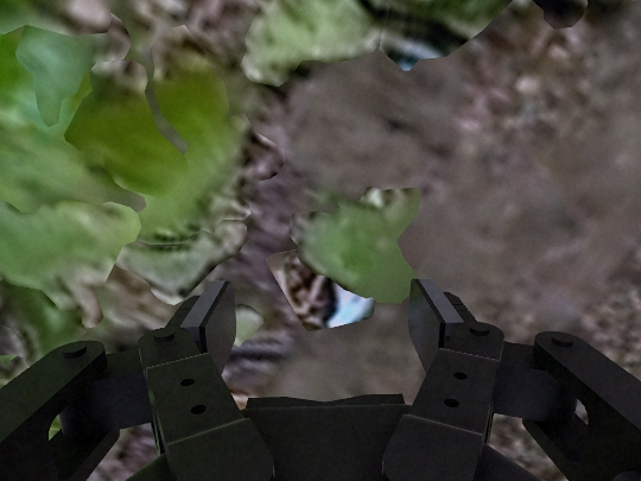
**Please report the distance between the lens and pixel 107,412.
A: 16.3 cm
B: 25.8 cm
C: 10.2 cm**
C

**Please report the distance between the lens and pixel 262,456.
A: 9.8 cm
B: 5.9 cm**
B

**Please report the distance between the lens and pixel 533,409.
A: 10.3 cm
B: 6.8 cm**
A

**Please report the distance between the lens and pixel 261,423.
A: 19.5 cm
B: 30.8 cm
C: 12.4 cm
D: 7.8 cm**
D

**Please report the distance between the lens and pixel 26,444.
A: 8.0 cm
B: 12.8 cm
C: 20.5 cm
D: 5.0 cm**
A

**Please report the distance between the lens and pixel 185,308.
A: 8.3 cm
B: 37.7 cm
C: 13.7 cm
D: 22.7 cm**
C

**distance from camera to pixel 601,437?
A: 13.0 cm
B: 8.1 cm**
B

